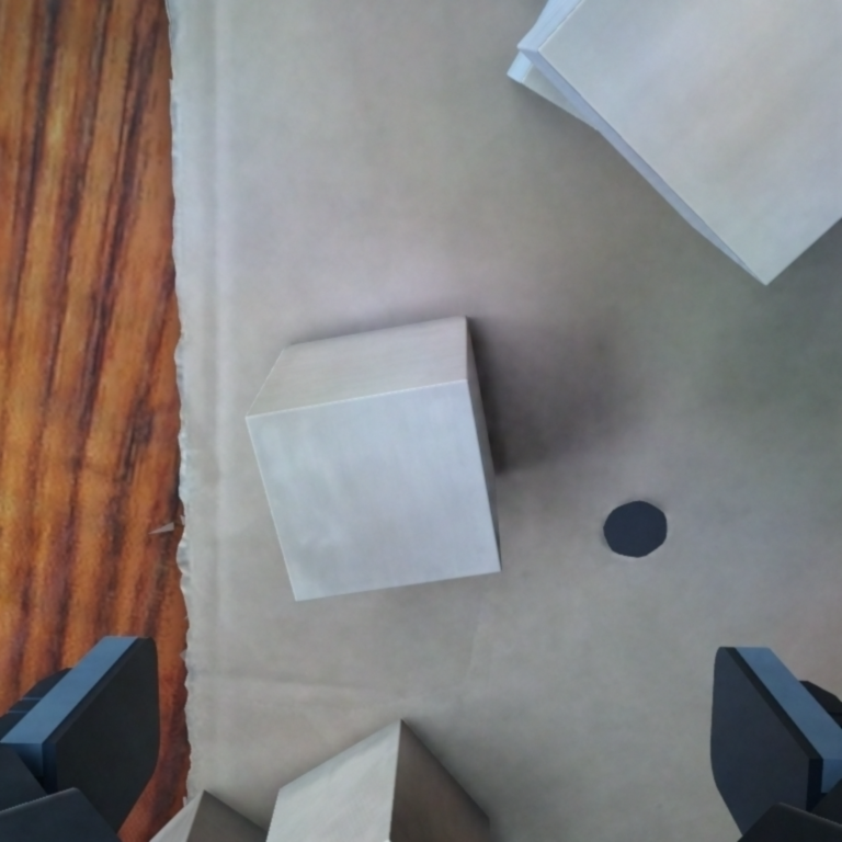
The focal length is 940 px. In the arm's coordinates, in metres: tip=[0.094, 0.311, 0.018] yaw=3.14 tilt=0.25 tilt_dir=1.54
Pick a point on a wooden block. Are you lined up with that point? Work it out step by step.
Wooden block: at (329, 414)
Going straight down, the gripper lands at: (443, 433)
Offset right in the picture ~ -0.030 m
Offset up in the picture ~ 0.005 m
Picture right, in the arm's axes = (cos(yaw), sin(yaw)) = (cos(3.14), sin(3.14)) = (-1.000, 0.002)
Picture up, in the arm's axes = (-sin(yaw), cos(yaw)) = (-0.002, -1.000)
Move = offset right * picture right + offset up * picture up = -0.030 * (-1.000, 0.002) + 0.005 * (-0.002, -1.000) = (0.030, -0.005) m
Target = tip + move = (0.094, 0.311) + (0.030, -0.005) = (0.124, 0.306) m
Length of the move = sqrt(0.030**2 + (-0.005)**2) = 0.030 m
Lined up (within 0.02 m)? 0.030 >= 0.02, so no
